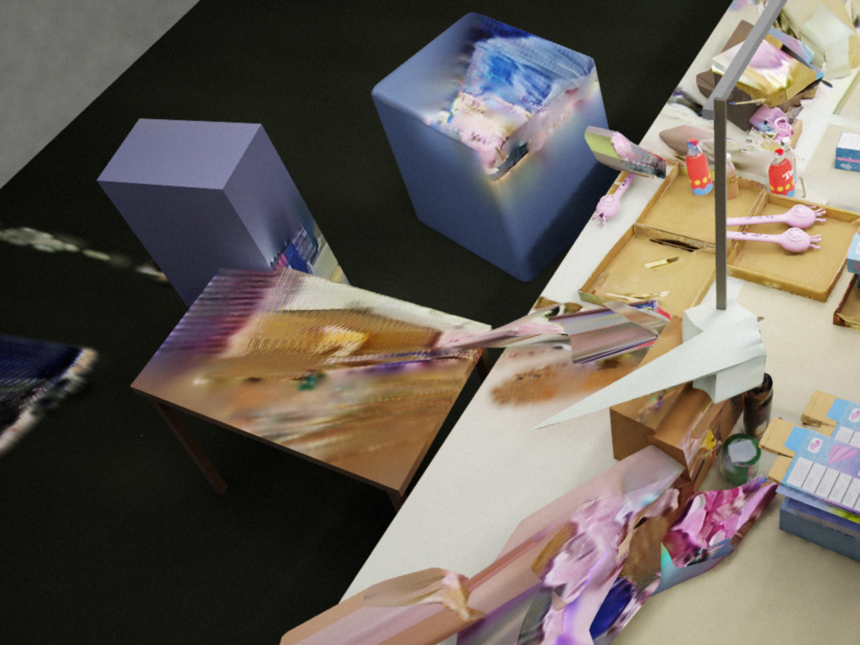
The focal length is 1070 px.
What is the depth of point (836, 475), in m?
2.728
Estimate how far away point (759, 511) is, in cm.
297.4
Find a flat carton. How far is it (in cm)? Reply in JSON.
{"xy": [837, 461], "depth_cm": 275.3}
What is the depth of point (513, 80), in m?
4.563
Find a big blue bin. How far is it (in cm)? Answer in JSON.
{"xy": [526, 99], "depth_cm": 445.8}
